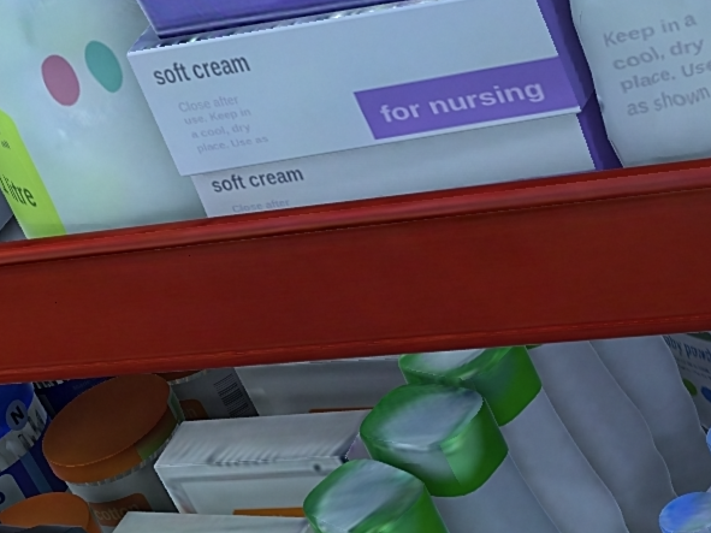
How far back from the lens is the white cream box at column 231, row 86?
67.8 cm.
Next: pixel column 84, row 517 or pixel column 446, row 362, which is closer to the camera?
Pixel column 446, row 362.
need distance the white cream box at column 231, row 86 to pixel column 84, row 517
47.1 cm.
